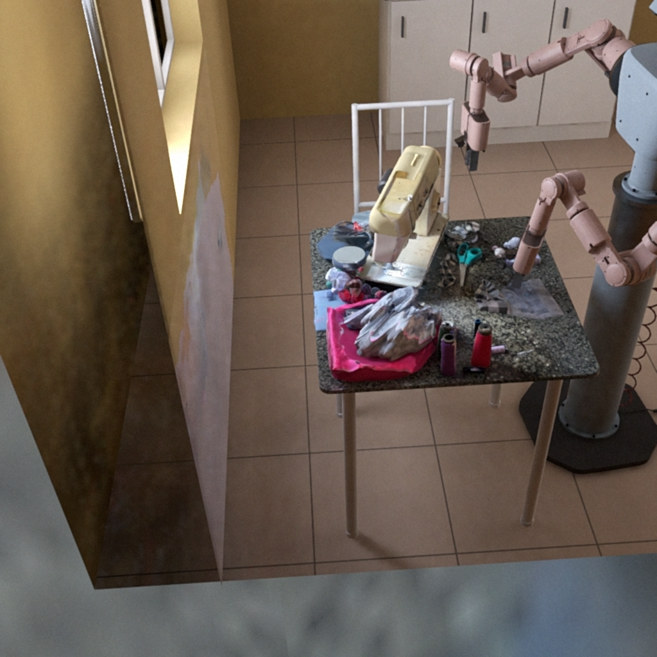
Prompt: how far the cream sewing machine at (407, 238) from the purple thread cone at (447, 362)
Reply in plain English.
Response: The distance of the cream sewing machine at (407, 238) from the purple thread cone at (447, 362) is about 0.38 meters.

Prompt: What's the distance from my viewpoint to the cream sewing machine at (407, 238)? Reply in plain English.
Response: From the lens, the cream sewing machine at (407, 238) is about 2.32 meters away.

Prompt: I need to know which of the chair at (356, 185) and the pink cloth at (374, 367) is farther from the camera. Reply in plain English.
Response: Checking the chair at (356, 185) against the pink cloth at (374, 367), the farther from the camera turns out to be the chair.

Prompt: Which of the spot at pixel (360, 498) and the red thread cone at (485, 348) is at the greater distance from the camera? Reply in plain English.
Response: Seen from the camera, of the spot at pixel (360, 498) and the red thread cone at (485, 348) the further one is the spot at pixel (360, 498).

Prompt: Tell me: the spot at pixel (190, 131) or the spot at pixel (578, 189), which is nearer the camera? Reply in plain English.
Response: Depth-wise, of the spot at pixel (190, 131) and the spot at pixel (578, 189), the nearer is the spot at pixel (578, 189).

